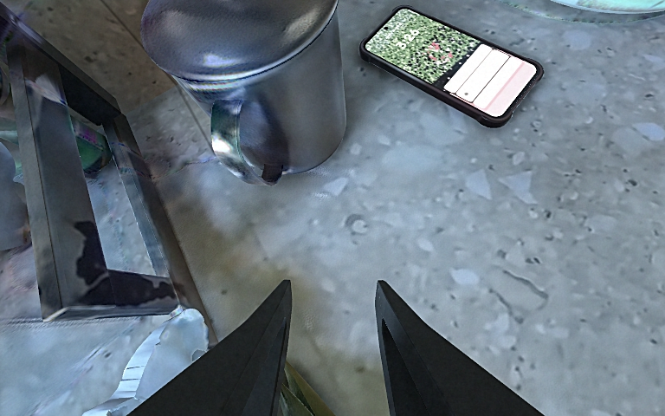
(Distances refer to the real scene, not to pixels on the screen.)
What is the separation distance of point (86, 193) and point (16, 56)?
117mm

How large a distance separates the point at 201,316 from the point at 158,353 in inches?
1.21

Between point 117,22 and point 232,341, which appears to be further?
point 117,22

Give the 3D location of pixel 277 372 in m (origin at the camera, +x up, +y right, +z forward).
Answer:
(-0.056, -0.019, 0.087)

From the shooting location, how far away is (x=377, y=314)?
105 millimetres

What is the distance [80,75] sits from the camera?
0.764 ft

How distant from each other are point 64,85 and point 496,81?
0.389 meters

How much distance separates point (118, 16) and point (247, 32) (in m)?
0.195

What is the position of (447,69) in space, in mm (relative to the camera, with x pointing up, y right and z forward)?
(137, 114, 254)

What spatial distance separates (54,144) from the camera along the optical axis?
161 mm

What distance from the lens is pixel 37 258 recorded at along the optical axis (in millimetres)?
125

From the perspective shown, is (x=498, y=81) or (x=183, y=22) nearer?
(x=183, y=22)

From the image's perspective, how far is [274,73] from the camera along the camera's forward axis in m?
0.138

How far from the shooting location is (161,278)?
0.191m

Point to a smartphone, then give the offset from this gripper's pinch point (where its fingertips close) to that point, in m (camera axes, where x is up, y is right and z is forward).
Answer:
[435,67], offset (0.176, 0.102, 0.147)

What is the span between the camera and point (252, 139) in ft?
0.621

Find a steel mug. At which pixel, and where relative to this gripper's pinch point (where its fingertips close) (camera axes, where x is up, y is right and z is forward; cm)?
[285, 123], offset (9.3, -3.3, 6.5)

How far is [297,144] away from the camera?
0.200 m

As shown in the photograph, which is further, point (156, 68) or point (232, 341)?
point (156, 68)
